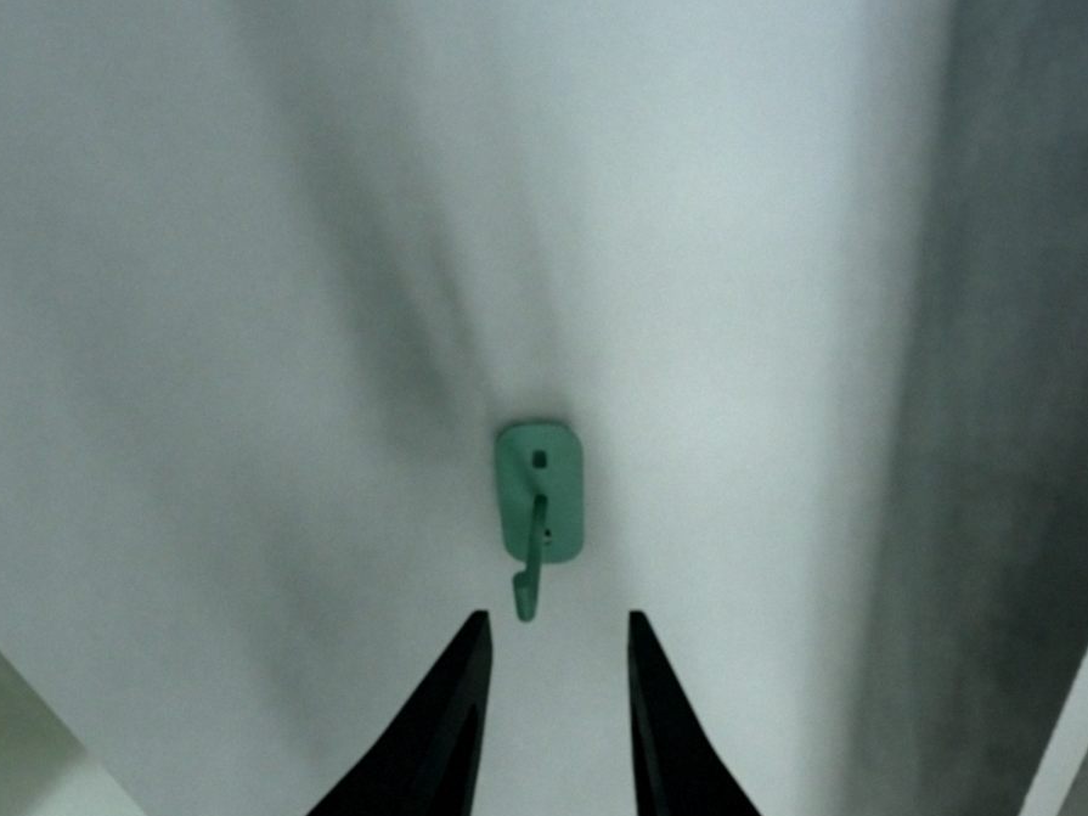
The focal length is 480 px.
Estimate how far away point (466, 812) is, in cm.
8.0
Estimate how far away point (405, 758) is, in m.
0.060
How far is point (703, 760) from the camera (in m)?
0.060
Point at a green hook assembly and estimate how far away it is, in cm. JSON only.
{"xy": [523, 527], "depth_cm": 13.3}
